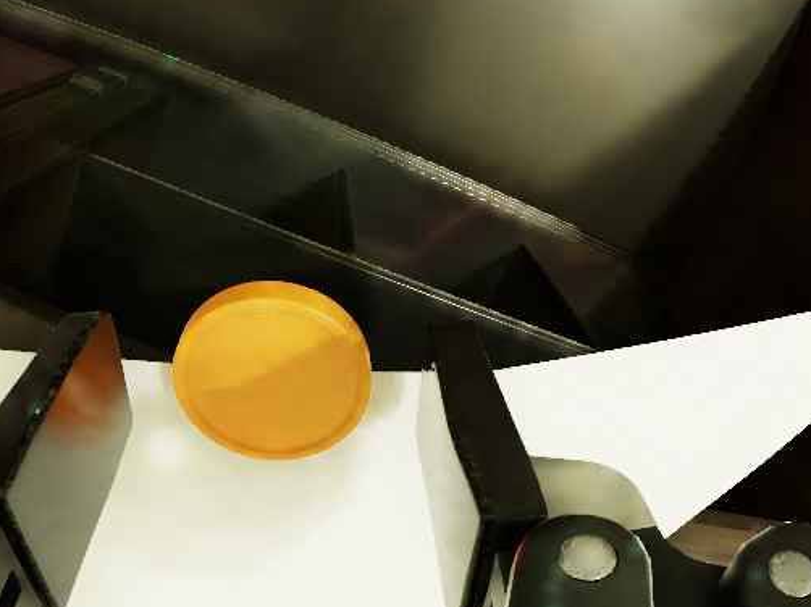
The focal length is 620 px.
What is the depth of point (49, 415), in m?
0.061
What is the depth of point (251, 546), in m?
0.115
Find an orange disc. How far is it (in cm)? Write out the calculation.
Location: (239, 367)
Opposite edges: (171, 370), (371, 370)
Apparent size = 371 - 171 = 200 px
Real size ≈ 3.1 cm
Distance from the camera = focal length * real size / apparent size = 620 * 3.1 / 200 = 9.6 cm
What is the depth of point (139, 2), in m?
0.323
